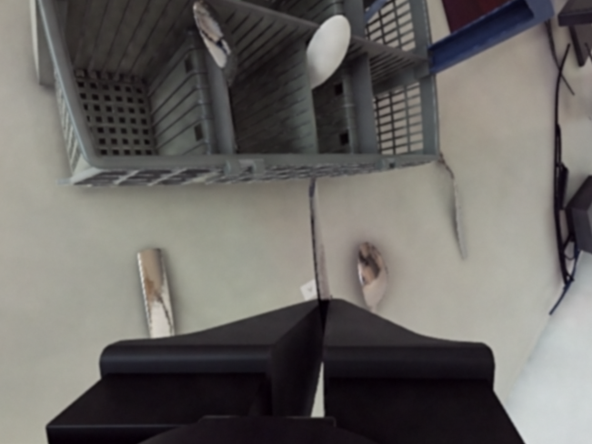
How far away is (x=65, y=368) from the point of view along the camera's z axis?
0.778 ft

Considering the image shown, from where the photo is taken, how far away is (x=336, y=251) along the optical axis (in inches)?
13.71

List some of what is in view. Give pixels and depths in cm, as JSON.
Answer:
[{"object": "cables", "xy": [562, 188], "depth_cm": 67.6}, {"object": "gray cutlery basket", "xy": [131, 4], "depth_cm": 16.5}, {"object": "white plastic spoon", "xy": [336, 34], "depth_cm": 19.5}, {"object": "silver knife", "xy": [322, 265], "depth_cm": 9.8}]

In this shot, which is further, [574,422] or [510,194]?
[510,194]

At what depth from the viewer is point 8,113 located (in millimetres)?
228

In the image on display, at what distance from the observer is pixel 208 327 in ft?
0.92

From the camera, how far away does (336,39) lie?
19.7 centimetres

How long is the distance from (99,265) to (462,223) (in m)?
0.41

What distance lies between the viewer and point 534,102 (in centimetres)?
63.0

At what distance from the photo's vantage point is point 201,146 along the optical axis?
0.19 m

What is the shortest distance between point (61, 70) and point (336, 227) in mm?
252

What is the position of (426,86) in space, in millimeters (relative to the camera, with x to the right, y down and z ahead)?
(102, -104, 254)

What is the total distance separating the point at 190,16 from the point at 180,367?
0.551ft

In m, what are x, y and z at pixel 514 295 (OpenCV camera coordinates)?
(0.383, 0.129, 0.556)

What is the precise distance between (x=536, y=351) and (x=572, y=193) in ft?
1.34

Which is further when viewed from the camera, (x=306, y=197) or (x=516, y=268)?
(x=516, y=268)

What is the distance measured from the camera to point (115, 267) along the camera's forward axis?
0.826ft

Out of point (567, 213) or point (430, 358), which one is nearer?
point (430, 358)
